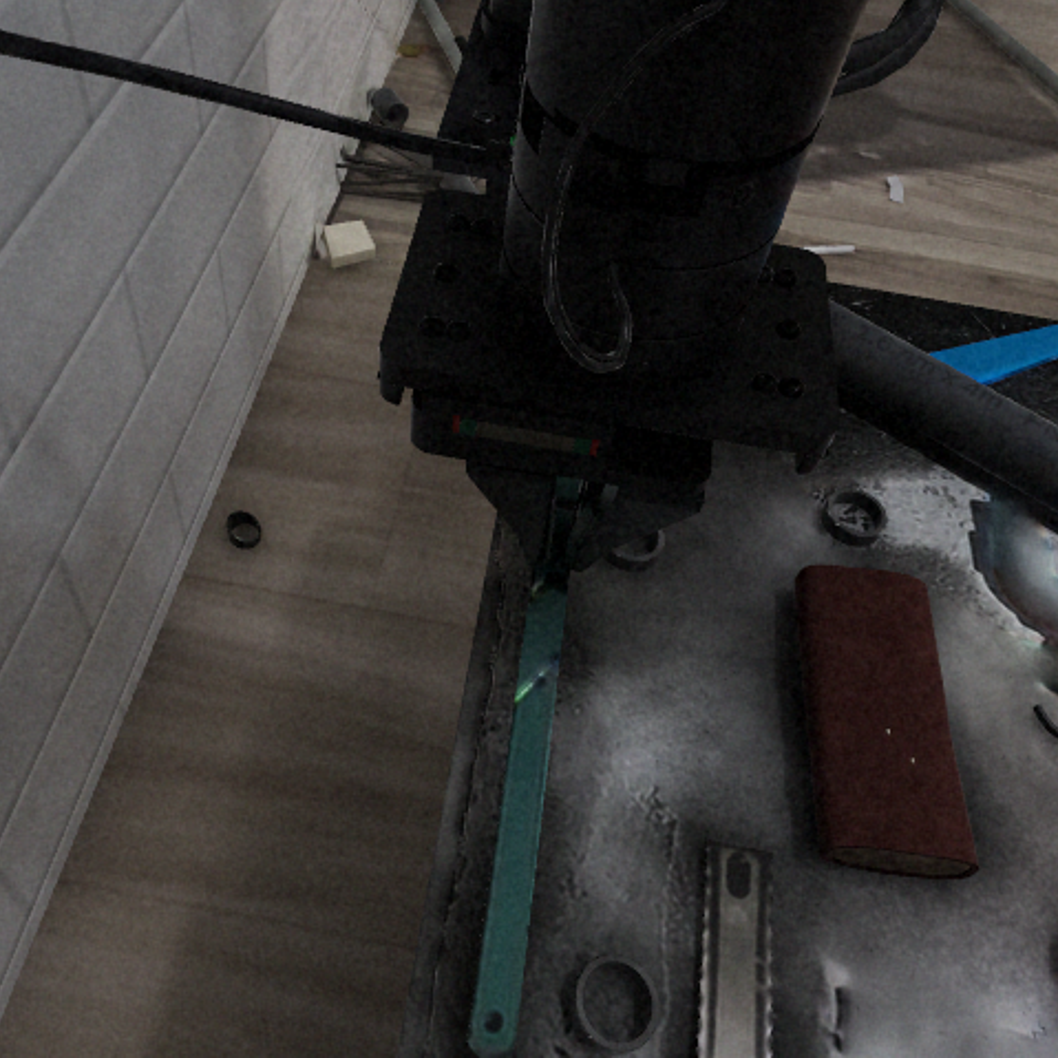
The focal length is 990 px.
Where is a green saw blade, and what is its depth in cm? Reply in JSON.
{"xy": [544, 597], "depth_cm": 29.9}
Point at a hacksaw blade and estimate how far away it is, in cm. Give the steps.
Pixel: (747, 877)
Edges: (702, 947), (773, 947)
Size in the image = 773 - 702 = 71 px
Physical size ≈ 1.9 cm
Distance from the camera = focal length × physical size / size in the image = 990 × 1.9 / 71 = 26.5 cm
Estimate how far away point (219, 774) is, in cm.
55.2
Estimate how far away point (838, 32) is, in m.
0.161
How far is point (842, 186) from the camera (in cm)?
97.7
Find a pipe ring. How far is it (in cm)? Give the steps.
Pixel: (650, 986)
Edges: (582, 1037), (647, 973)
Size in the image = √((647 - 582)² + (1037 - 973)²) = 91 px
Physical size ≈ 2.3 cm
Distance from the camera = focal length × physical size / size in the image = 990 × 2.3 / 91 = 25.0 cm
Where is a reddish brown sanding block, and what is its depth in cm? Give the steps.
Pixel: (902, 780)
Edges: (868, 567), (900, 876)
Size in the image = √((900 - 868)² + (876 - 567)²) = 311 px
Physical size ≈ 9.5 cm
Distance from the camera = focal length × physical size / size in the image = 990 × 9.5 / 311 = 30.2 cm
